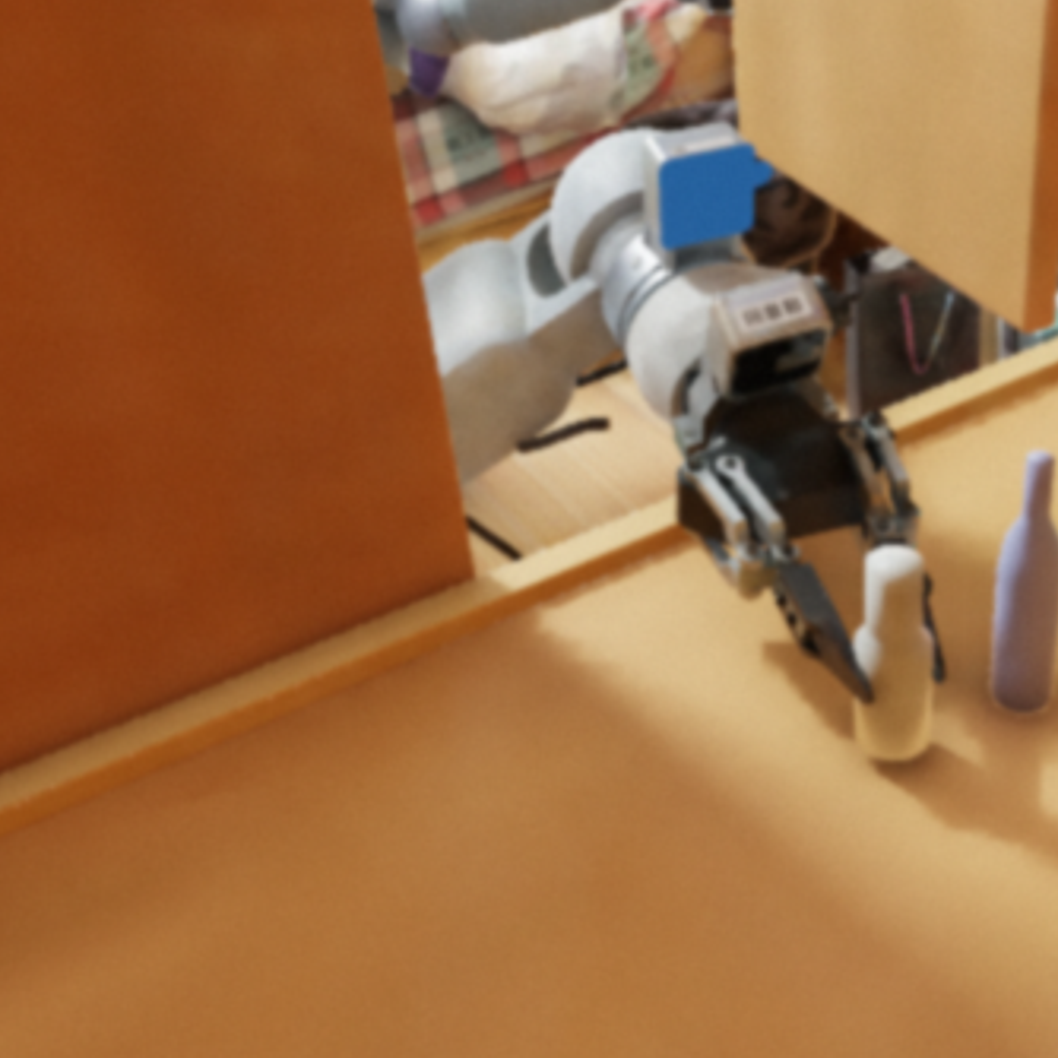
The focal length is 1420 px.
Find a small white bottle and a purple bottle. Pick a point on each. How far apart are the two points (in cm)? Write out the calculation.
Small white bottle: at (888, 669), depth ≈ 49.2 cm
Purple bottle: at (1018, 565), depth ≈ 50.4 cm
Offset across the image ≈ 6.0 cm
Depth offset = 50.4 - 49.2 = 1.2 cm
Distance = √(offset across the image² + depth offset²) = √(6.0² + 1.2²) = 6.1 cm
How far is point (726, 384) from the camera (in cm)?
54.9
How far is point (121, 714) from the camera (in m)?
0.559
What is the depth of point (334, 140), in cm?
50.4
